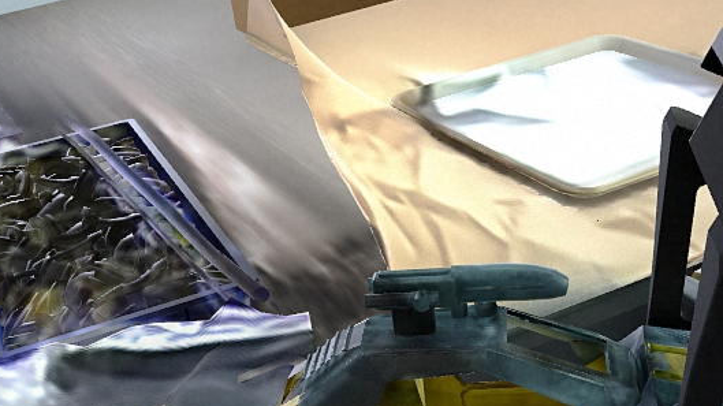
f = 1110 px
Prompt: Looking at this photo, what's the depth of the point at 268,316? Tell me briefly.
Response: Looks like 107.4 cm.

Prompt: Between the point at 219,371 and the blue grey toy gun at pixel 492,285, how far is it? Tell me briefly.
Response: About 72.1 cm.

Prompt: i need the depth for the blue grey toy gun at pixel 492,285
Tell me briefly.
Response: 32.9 cm or so.

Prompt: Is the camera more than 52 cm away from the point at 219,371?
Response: Yes.

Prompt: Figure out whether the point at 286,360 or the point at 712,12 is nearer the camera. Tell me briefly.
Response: The point at 286,360 sits closer.

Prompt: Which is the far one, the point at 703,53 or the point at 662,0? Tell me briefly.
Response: The point at 662,0 is more distant.

